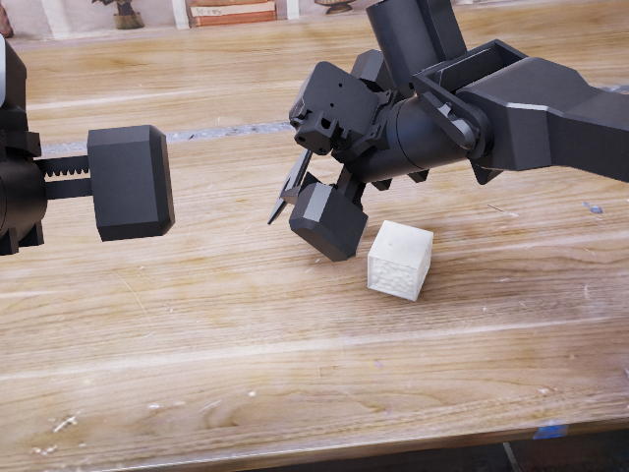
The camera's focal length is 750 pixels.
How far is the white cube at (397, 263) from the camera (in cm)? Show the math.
Real span ≈ 7.4 cm
Edges: (389, 293), (408, 226)
Span in the image = √((408 − 389)² + (293 − 226)²) = 70 px
Depth = focal length × real span / span in the image = 750 × 7.4 / 70 = 79.3 cm
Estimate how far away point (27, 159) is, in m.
0.397
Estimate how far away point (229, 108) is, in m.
1.028
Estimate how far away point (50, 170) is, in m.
0.415
